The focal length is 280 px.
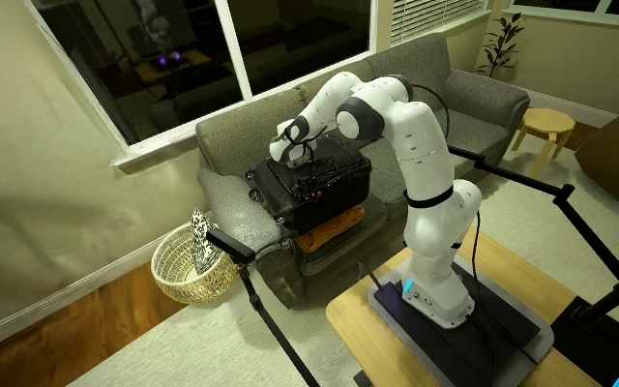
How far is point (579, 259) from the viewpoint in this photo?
5.706 ft

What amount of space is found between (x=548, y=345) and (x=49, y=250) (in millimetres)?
2379

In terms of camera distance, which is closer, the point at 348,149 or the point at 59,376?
the point at 348,149

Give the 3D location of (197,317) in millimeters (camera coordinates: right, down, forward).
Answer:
(-691, 768, 1727)

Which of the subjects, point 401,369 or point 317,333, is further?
point 317,333

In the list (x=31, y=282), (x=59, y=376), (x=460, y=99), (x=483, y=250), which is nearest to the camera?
(x=483, y=250)

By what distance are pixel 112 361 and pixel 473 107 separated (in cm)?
294.1

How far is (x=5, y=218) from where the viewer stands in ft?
4.743

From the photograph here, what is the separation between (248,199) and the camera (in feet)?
4.880

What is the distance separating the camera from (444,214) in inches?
24.72

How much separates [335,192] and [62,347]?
6.265 feet

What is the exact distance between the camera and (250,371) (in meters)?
1.488

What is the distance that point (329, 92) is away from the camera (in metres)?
0.708

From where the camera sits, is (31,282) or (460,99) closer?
(31,282)

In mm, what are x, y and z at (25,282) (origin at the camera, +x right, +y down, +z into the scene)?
(-1699, 535, 1672)

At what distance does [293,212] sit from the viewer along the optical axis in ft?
3.931

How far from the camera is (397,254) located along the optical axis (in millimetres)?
1074

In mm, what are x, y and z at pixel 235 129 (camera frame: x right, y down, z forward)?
(-428, -372, 1614)

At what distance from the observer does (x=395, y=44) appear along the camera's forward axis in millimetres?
2409

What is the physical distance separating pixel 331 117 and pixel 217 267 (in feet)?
4.010

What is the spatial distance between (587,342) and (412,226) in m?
0.661

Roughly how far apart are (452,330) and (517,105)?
6.068 ft

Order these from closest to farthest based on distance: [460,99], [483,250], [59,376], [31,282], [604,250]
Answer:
[604,250]
[483,250]
[59,376]
[31,282]
[460,99]
